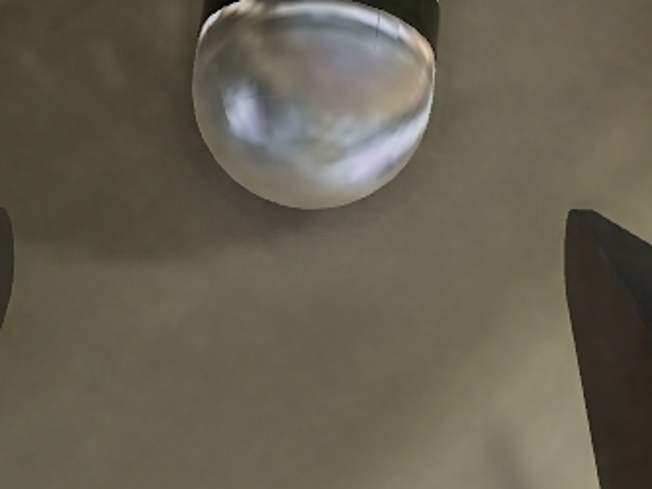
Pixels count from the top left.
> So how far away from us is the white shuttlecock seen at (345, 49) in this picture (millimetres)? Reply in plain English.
Measured from the camera, the white shuttlecock seen at (345, 49) is 158 mm away.
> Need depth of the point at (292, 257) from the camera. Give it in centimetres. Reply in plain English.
Looking through the camera, the point at (292, 257) is about 17.4 cm away.
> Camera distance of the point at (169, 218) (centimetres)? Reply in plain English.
The range from the camera to the point at (169, 218) is 17.7 cm.
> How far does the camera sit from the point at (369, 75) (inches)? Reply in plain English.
Seen from the camera, the point at (369, 75) lies at a depth of 6.2 in.
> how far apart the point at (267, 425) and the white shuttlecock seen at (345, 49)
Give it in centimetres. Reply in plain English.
The real-world distance between the point at (267, 425) and the white shuttlecock seen at (345, 49) is approximately 4.1 cm.
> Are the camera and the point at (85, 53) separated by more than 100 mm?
Yes
